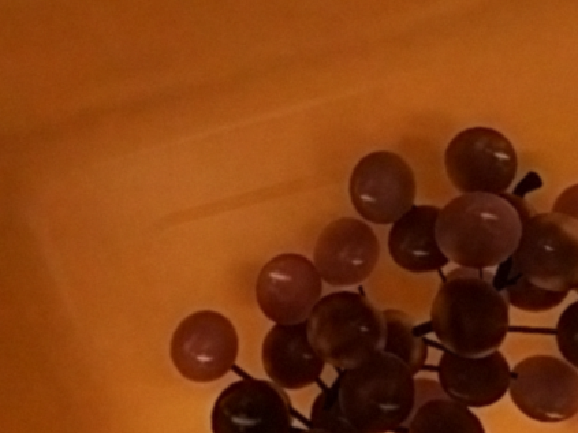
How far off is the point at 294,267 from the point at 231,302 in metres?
0.049

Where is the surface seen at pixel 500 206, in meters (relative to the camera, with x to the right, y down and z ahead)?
(0.042, -0.002, 0.077)

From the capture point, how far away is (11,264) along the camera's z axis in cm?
13.3

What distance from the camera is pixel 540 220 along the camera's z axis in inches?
3.10

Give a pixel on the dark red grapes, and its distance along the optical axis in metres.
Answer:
(483,323), 0.076 metres

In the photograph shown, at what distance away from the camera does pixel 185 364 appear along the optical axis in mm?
99

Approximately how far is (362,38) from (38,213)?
10.6cm

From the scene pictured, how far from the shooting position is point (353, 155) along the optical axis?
128 mm

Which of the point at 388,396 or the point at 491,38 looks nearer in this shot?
the point at 388,396

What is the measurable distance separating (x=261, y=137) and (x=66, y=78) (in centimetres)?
5.4

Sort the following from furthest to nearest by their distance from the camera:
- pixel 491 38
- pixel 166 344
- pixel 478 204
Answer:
1. pixel 166 344
2. pixel 491 38
3. pixel 478 204

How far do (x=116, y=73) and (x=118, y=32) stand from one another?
20mm

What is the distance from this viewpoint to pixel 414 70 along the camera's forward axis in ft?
0.399

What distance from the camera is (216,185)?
0.431 feet

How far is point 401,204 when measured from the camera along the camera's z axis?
91mm

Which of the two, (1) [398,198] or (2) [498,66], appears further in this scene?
(2) [498,66]

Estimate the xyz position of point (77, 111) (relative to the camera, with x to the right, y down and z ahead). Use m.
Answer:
(-0.050, -0.025, 0.110)

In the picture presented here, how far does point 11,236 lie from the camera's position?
134 mm
